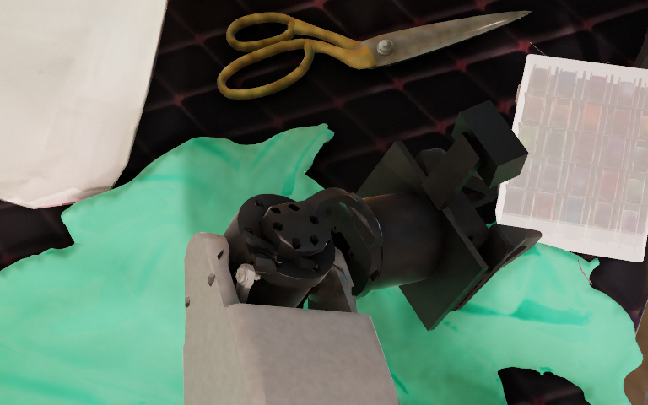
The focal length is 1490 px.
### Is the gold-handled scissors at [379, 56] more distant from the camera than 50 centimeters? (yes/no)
Yes

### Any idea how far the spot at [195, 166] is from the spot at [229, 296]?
28.8 centimeters

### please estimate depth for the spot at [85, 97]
110.9 centimeters

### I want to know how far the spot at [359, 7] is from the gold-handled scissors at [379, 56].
5.2 centimeters

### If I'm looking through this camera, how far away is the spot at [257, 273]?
81.2 centimeters

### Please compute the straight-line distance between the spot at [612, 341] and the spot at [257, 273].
29.6 centimeters

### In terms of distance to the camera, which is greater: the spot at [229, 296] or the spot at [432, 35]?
The spot at [432, 35]

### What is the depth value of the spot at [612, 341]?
99.2 centimeters

